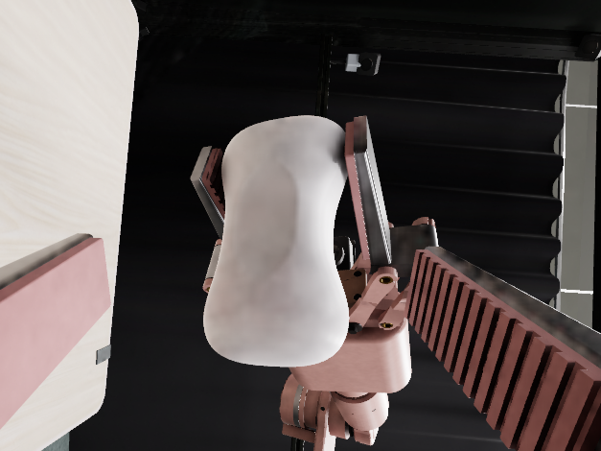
### Across and up/down, how far is pixel (335, 357) from where the TCP is pointing in millimeters? Reply in plain English.
Needs 45 mm to the right and 93 mm down to point at pixel (335, 357).

### Across and up/down, how far is pixel (275, 233) from where the TCP is pointing in millimeters? Reply in plain English.
Needs 5 mm to the right and 7 mm up to point at pixel (275, 233).

### How far is it, along the gripper's heading, from the fingertips to pixel (275, 233) in millimeters? Tell me briefly.
Something like 8 mm.

